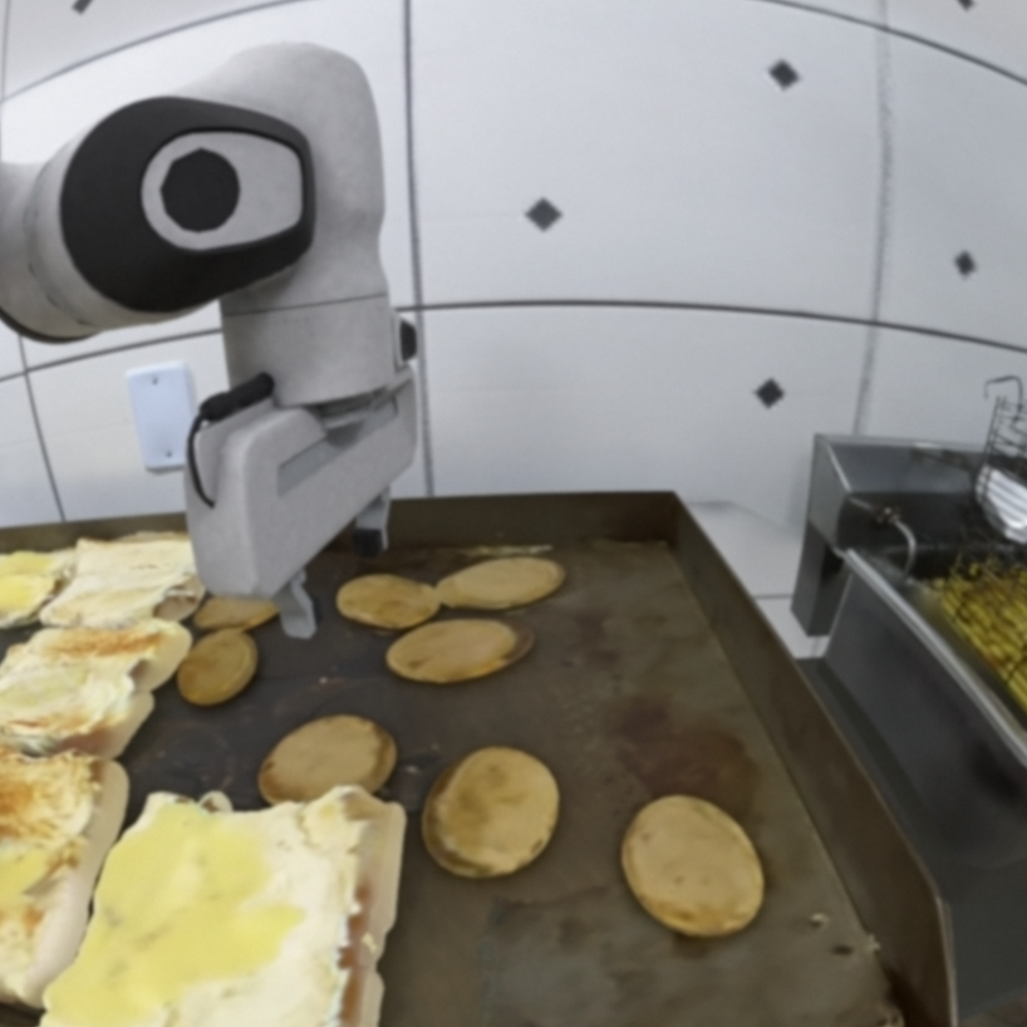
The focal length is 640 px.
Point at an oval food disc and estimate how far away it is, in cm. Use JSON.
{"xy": [491, 650], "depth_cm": 45.1}
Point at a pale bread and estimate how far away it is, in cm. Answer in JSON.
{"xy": [182, 912], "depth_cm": 23.8}
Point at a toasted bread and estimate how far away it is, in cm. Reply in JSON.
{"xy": [14, 861], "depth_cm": 24.9}
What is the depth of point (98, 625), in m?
0.473
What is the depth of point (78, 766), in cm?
29.9
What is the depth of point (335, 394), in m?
0.278
